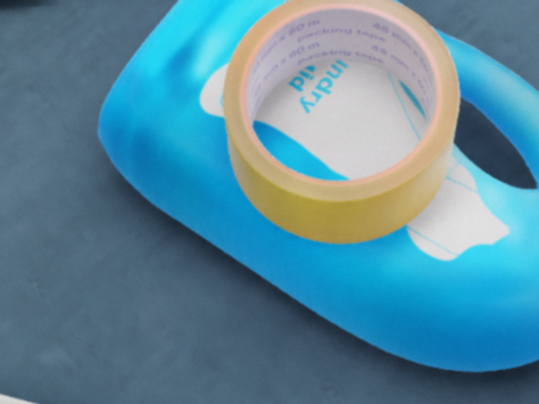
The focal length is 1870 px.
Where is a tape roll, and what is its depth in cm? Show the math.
Pixel: (397, 41)
Edge pixels: (225, 121), (457, 121)
Apparent size = 457 - 225 = 232 px
Actual size ≈ 9.4 cm
Distance from the camera = focal length · actual size / apparent size = 1870 · 9.4 / 232 = 75.8 cm
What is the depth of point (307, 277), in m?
0.808
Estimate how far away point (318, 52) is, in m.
0.810
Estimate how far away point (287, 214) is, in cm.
77.4
